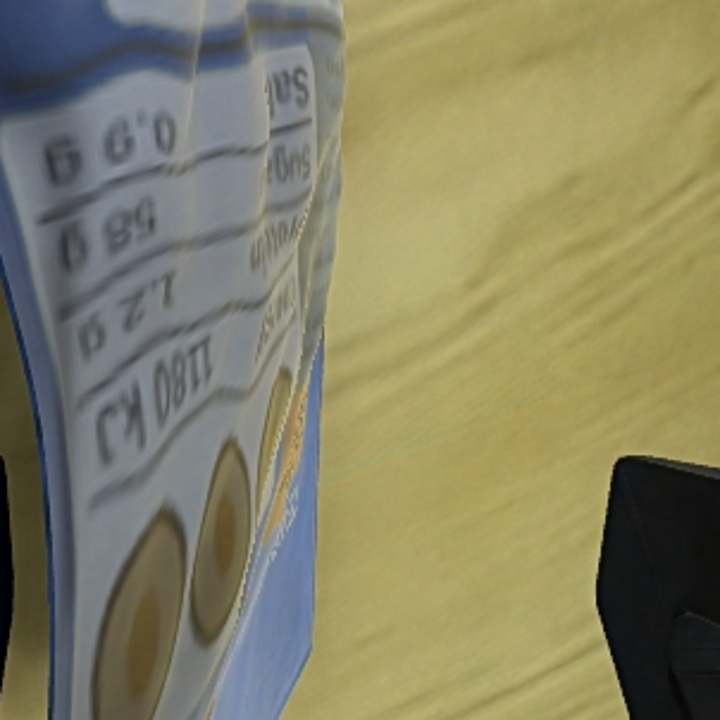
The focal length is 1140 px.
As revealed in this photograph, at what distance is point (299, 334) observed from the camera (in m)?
0.126

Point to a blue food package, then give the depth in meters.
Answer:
(67,1), 0.063 meters

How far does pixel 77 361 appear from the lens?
2.81 inches

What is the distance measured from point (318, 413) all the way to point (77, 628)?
0.392 feet

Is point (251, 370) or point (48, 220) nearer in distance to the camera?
point (48, 220)

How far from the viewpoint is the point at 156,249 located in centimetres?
7.8

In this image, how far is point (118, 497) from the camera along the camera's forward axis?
7.8cm

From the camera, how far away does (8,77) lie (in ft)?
0.197

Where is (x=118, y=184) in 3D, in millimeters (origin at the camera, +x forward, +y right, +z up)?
(71, -15, 11)

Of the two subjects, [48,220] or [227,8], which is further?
[227,8]

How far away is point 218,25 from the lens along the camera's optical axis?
8.6 cm

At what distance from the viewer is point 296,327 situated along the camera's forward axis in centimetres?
12.5

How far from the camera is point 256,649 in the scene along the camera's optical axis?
171 millimetres

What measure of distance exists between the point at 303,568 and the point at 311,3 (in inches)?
4.30

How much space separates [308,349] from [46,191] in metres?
0.079

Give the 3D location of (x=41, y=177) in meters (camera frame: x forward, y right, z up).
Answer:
(0.064, -0.019, 0.011)
